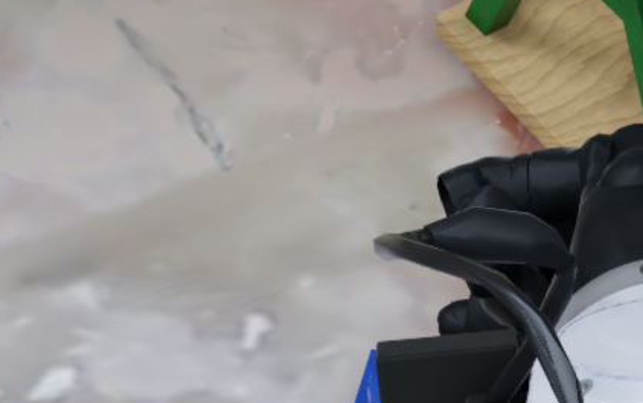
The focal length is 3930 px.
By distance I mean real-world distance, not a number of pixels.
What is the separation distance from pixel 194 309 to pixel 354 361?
0.192 feet

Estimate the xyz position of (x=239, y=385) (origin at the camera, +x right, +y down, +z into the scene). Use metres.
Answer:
(-0.027, 0.060, 1.293)

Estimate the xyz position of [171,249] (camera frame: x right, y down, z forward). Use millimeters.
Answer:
(-51, 16, 1333)

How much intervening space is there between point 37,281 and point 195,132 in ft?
0.280

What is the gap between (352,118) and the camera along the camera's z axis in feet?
4.499

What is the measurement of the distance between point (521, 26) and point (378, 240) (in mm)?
409

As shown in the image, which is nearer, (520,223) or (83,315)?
(520,223)

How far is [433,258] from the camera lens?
0.949 m

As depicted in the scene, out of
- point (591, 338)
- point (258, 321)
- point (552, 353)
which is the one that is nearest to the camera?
point (552, 353)

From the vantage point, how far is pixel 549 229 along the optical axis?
1031 millimetres

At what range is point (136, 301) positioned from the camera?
1318 mm

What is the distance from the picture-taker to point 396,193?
1.348m

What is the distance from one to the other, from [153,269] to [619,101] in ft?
0.566

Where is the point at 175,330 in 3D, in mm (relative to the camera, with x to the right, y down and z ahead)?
(-49, 43, 1309)

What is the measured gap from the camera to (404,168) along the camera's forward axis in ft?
4.446

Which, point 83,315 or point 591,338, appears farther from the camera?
point 83,315

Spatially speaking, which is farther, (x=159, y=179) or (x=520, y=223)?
(x=159, y=179)

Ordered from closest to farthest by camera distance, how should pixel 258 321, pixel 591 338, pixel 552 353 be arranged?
pixel 552 353
pixel 591 338
pixel 258 321

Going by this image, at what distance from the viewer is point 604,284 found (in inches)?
42.00

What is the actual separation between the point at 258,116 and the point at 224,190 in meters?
0.036

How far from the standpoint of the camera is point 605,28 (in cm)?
138.0

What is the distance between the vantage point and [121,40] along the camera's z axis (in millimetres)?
1399

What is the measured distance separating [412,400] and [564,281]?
0.066 m
